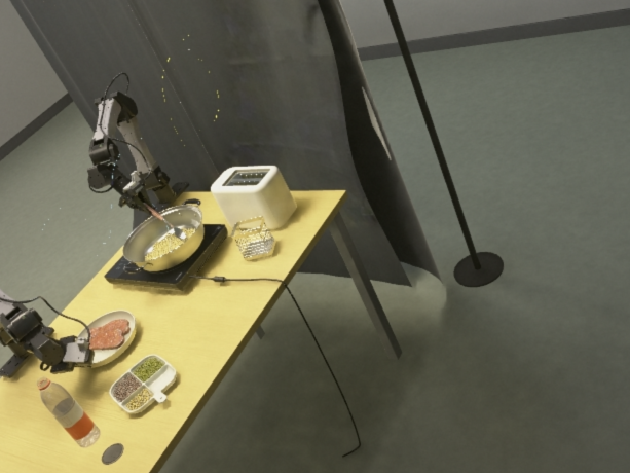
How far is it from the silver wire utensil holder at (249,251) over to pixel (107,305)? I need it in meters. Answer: About 0.5 meters, straight-line.
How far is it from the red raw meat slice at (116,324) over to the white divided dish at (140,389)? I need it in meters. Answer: About 0.3 meters, straight-line.
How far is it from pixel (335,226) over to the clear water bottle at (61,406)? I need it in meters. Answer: About 1.0 meters, straight-line.
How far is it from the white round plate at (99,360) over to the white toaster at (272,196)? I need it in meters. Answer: About 0.7 meters, straight-line.
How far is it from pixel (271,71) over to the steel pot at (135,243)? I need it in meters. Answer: About 0.8 meters, straight-line.
